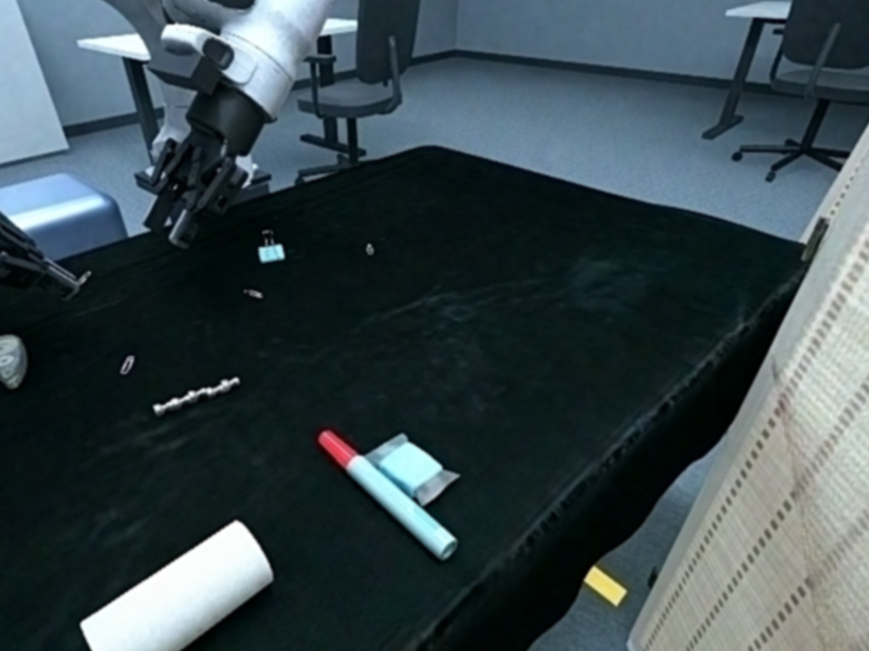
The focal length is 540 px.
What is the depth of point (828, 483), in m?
0.546
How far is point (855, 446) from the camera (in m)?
0.513
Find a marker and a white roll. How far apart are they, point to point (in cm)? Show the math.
Marker: at (384, 492), depth ≈ 40.3 cm
White roll: at (211, 565), depth ≈ 32.6 cm
Difference in the image plane ≈ 10.6 cm
Depth difference = 40.3 − 32.6 = 7.7 cm
Total distance = √(difference in the image plane² + depth difference²) = √(10.6² + 7.7²) = 13.1 cm
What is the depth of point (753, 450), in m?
0.652
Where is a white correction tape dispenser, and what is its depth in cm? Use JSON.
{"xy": [5, 361], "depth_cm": 54.7}
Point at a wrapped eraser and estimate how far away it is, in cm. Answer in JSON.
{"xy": [407, 477], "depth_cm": 41.8}
